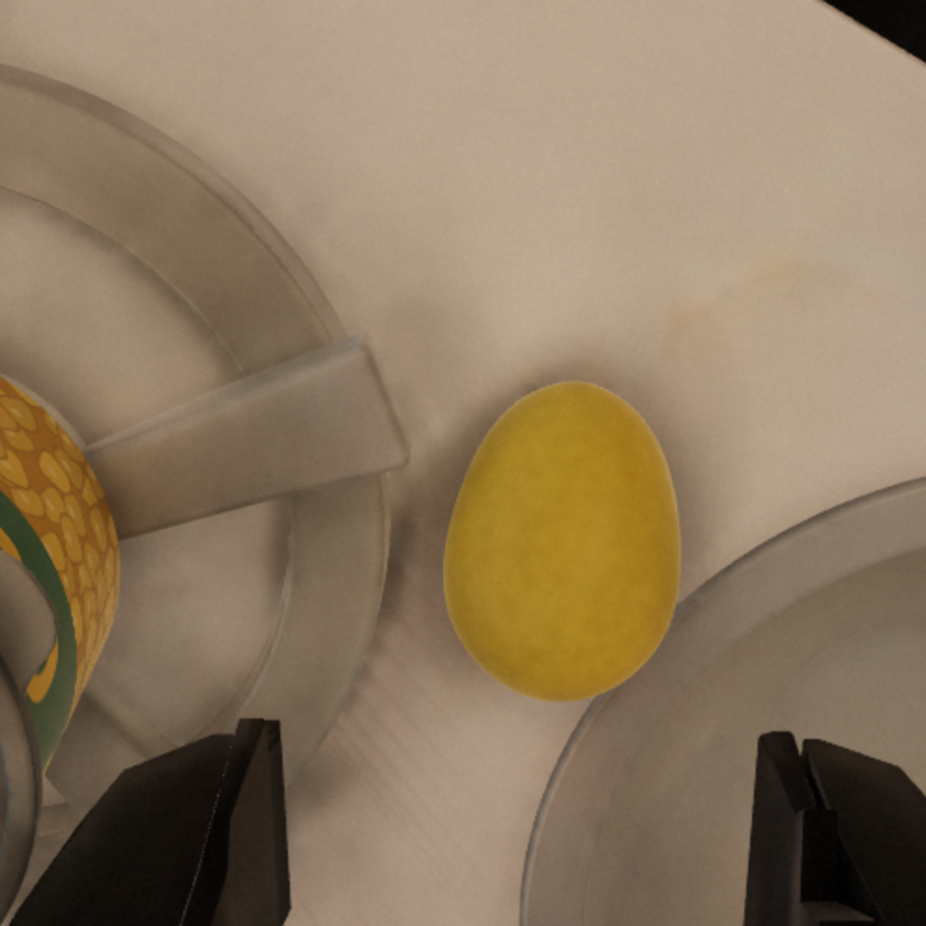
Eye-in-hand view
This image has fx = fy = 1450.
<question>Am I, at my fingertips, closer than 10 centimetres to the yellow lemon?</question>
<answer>Yep</answer>
